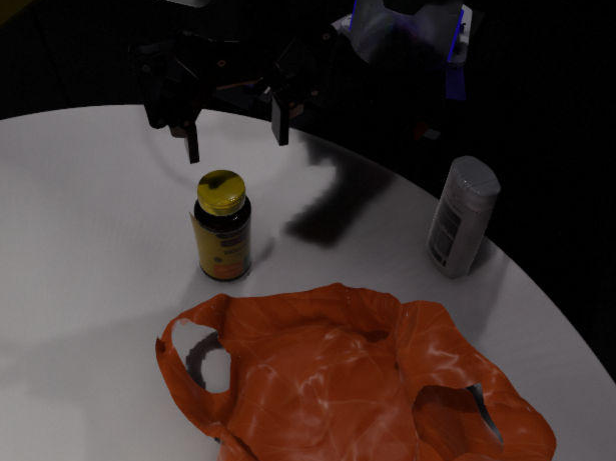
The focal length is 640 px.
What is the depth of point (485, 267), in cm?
59.0
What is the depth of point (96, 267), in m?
0.602
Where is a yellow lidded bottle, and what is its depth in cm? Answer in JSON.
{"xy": [232, 233], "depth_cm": 53.4}
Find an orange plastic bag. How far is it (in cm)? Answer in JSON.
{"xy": [286, 448], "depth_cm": 47.8}
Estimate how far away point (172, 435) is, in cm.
48.8
